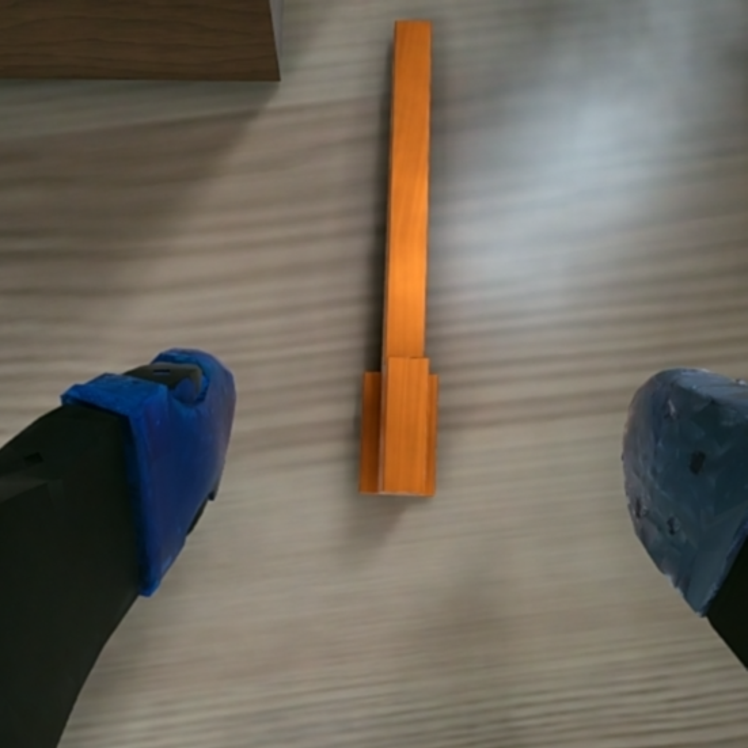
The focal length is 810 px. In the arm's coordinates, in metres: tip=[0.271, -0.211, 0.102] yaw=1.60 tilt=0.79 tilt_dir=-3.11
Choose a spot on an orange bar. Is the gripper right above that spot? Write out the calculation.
Orange bar: at (386, 437)
Where the gripper would land: (407, 393)
Error right in the image ≈ -0.003 m
Error up in the image ≈ -0.009 m
Image right, in the arm's axes = (cos(yaw), sin(yaw)) = (cos(1.60), sin(1.60)) = (-0.029, 1.000)
Image up, in the arm's axes = (-sin(yaw), cos(yaw)) = (-1.000, -0.029)
Move = error right × image right + error up × image up = -0.003 × (-0.029, 1.000) + (-0.009) × (-1.000, -0.029) = (0.009, -0.003) m
New position = tip + move = (0.271, -0.211) + (0.009, -0.003) = (0.280, -0.214) m
Length of the move = √(0.009² + (-0.003)²) = 0.009 m
Lined up (within 0.02 m)? 0.009 < 0.02, so yes
